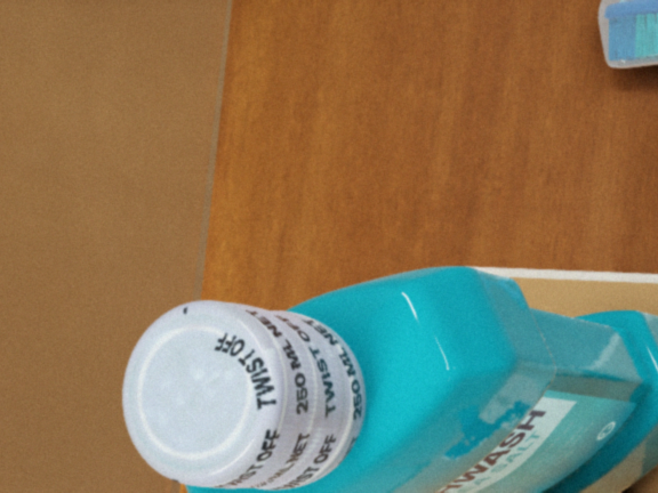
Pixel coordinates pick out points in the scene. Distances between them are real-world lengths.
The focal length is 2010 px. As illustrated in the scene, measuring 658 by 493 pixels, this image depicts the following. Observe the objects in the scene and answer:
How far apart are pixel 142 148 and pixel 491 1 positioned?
0.12 metres

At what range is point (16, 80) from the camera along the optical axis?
58.1 centimetres

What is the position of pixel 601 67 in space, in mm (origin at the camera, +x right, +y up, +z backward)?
(83, 54, -610)

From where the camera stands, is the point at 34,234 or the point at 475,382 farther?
the point at 34,234

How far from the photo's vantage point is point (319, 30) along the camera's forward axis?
660mm

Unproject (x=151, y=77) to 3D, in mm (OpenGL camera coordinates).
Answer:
(-57, 54, -640)

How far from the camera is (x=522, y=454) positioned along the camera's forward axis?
0.41 m

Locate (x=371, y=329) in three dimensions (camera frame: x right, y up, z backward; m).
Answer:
(0.008, -0.015, -0.364)

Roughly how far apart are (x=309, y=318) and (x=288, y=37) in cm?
31.6

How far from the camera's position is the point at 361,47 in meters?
0.65

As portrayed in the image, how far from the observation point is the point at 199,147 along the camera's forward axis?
66.6cm

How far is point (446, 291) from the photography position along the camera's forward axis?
0.37 metres

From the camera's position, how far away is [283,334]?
1.123 ft

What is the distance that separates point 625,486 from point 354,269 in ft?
0.62

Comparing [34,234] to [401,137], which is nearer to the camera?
[34,234]

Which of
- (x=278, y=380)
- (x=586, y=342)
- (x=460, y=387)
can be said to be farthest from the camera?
(x=586, y=342)

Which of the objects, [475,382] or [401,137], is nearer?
[475,382]

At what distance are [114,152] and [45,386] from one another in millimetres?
78

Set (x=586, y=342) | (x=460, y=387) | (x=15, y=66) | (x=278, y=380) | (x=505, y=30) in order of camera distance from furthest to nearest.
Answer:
1. (x=505, y=30)
2. (x=15, y=66)
3. (x=586, y=342)
4. (x=460, y=387)
5. (x=278, y=380)

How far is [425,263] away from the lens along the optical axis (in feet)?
2.07

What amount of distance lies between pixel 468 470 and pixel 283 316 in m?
0.06

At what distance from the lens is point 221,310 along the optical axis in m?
0.34
